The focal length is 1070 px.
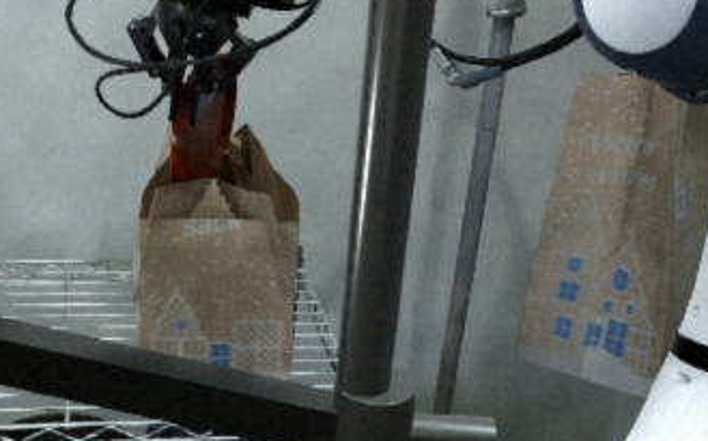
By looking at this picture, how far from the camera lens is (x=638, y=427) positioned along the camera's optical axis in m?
0.71

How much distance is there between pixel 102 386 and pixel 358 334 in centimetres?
12.7

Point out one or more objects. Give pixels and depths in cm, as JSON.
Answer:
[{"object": "pole stand", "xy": [448, 375], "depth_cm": 167.7}]

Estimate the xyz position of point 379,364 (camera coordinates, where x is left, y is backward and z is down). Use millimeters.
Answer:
(-12, -496, 67)

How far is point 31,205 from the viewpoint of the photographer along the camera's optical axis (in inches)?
60.34

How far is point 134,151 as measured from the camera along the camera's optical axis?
1.55m

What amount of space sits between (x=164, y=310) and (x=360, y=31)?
0.59 m

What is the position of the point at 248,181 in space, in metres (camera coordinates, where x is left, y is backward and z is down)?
(0.120, -1.207, -0.043)

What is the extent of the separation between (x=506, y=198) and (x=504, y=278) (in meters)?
0.15

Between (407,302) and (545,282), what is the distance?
0.52 metres

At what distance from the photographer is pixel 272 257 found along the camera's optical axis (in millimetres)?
1163

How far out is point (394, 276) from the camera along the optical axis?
480mm

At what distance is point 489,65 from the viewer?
81.3 centimetres

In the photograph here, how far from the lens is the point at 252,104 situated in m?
1.57

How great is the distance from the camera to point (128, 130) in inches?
60.27
